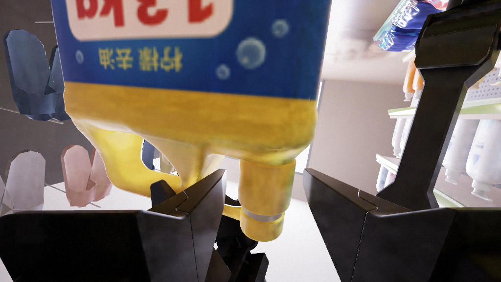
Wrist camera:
Q1. Along the gripper's forward direction, how far do the fingertips have left to pixel x=158, y=196?
A1. 0.8cm

Q2. So if I just push forward from here, do I pass within 3cm of pixel x=158, y=196?
(1) No
(2) Yes
A2. 1

Q3. After a 39cm push forward along its pointing axis, is the end effector still shy of pixel x=442, y=36?
(1) No
(2) Yes
A3. 1

Q4. State the up/down offset of pixel x=442, y=36 from the gripper's pointing line in the tool frame.
(1) 10.6cm up
(2) 10.6cm down
A4. 1

Q5. For alignment with pixel x=442, y=36, would you move the gripper left or right?
(1) left
(2) right
A5. 2

